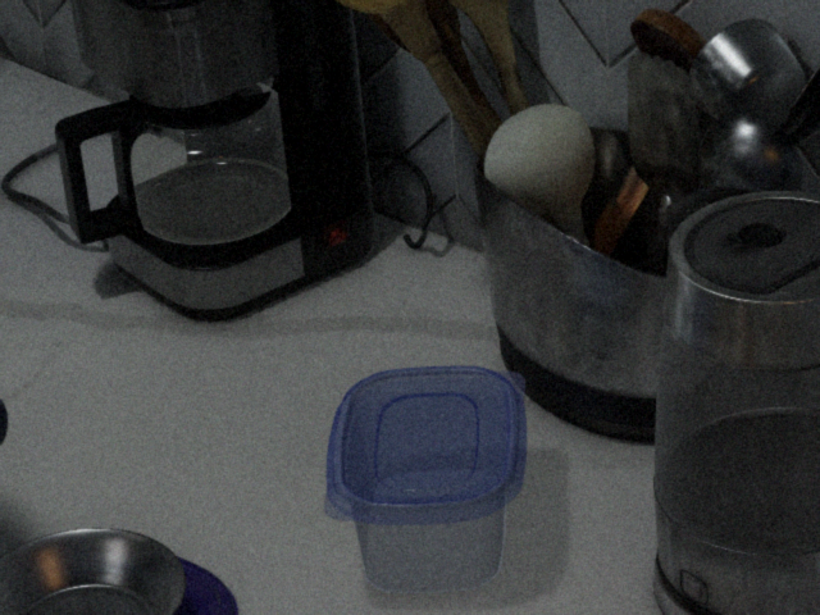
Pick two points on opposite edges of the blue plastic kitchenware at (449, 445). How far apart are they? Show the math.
Physical size ≈ 12.2 cm
Edges: (328, 445), (526, 445)
Size in the image = 526 - 328 = 198 px
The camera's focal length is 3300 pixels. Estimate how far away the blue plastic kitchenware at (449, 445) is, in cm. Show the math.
Depth = focal length × physical size / size in the image = 3300 × 12.2 / 198 = 203.3 cm
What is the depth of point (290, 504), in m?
2.093
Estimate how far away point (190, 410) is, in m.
2.194
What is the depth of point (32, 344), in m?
2.281
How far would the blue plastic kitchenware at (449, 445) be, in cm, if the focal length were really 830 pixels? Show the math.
Depth = focal length × physical size / size in the image = 830 × 12.2 / 198 = 51.1 cm
